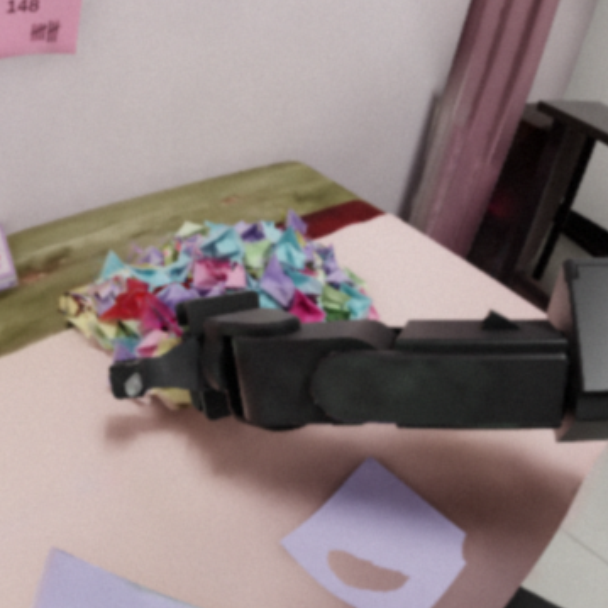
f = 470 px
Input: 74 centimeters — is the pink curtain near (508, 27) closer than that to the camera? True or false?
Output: false
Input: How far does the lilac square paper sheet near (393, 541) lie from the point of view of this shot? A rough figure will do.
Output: about 40 centimeters
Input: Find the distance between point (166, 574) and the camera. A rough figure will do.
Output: about 35 centimeters
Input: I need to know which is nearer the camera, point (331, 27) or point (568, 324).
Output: point (568, 324)
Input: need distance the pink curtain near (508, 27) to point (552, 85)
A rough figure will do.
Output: about 100 centimeters
